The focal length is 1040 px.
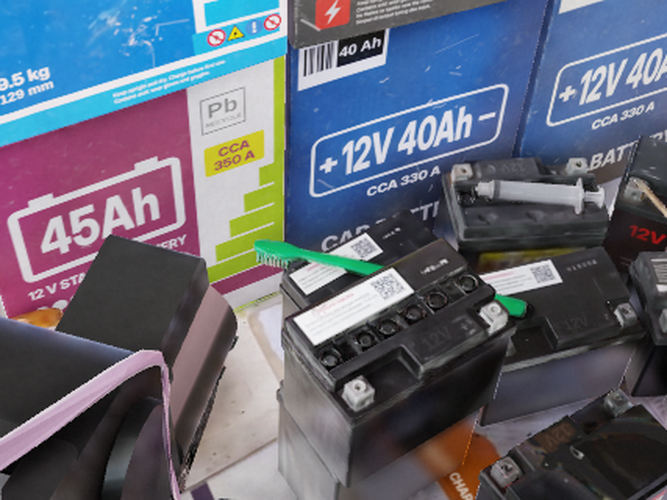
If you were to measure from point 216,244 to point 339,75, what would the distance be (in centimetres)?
15.0

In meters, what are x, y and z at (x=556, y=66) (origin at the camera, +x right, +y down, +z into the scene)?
(0.166, -0.137, 0.776)

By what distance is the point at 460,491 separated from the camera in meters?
0.715

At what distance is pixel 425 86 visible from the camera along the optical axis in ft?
2.409

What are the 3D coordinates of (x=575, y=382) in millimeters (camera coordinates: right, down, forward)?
(172, 94, 741)

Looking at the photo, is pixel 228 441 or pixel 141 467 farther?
pixel 228 441

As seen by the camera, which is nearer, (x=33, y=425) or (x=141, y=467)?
(x=33, y=425)

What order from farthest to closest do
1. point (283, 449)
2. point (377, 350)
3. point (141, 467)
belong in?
point (283, 449), point (377, 350), point (141, 467)

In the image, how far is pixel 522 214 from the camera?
30.09 inches

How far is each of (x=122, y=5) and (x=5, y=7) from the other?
0.208 ft

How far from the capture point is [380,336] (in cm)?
56.1

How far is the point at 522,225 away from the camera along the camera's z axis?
759 millimetres

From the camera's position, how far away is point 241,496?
0.706 meters

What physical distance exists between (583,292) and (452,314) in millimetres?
184

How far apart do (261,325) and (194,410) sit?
0.426 meters

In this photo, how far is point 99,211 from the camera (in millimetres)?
653

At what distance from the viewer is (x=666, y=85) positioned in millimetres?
855

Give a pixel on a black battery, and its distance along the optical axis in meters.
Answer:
(392,350), 0.554 meters
